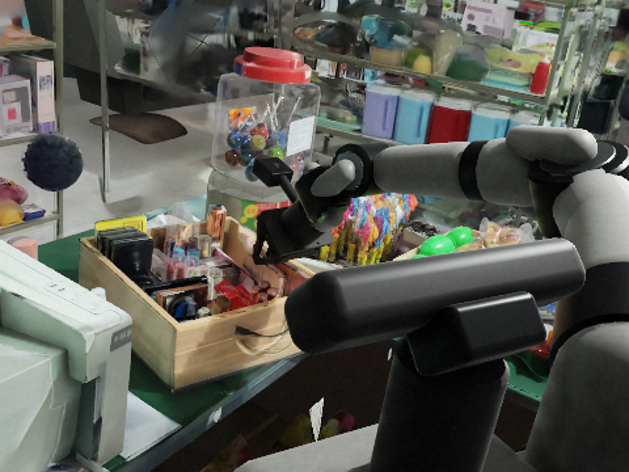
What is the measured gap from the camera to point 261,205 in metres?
1.226

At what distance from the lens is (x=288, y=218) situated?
946 mm

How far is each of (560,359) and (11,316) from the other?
1.722ft

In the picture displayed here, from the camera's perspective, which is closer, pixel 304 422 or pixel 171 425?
pixel 171 425

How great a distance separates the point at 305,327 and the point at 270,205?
2.989ft

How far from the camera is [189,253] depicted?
1.056 m

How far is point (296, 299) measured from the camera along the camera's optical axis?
1.091ft

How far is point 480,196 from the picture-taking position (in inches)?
29.16

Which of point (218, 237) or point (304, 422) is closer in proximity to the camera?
point (218, 237)

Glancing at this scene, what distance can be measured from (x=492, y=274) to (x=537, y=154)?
12.92 inches

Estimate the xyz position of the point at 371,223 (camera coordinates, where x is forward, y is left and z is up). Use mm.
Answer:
(1163, -91, 20)

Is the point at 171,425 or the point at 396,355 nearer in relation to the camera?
the point at 396,355

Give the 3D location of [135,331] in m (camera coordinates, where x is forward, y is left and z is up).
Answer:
(0.924, 0.229, -0.121)

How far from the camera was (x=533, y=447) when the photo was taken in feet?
1.533

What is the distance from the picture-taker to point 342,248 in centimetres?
133.7

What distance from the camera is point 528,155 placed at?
0.677m

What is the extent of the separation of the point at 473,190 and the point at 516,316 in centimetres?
40.0
